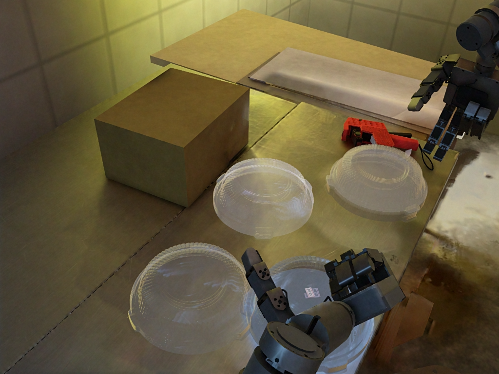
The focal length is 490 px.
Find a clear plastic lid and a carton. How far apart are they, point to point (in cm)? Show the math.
Clear plastic lid: at (397, 171), depth ≈ 118.4 cm
Carton: at (146, 152), depth ≈ 112.5 cm
Gap across the image ≈ 59.9 cm
Depth gap = 118.4 - 112.5 = 5.9 cm
Total distance = √(gap across the image² + depth gap²) = √(59.9² + 5.9²) = 60.2 cm
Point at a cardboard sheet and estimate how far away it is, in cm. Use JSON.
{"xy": [409, 126], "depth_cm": 153.1}
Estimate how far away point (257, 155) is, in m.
1.35
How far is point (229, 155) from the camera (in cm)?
129.8
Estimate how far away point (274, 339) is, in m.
0.43
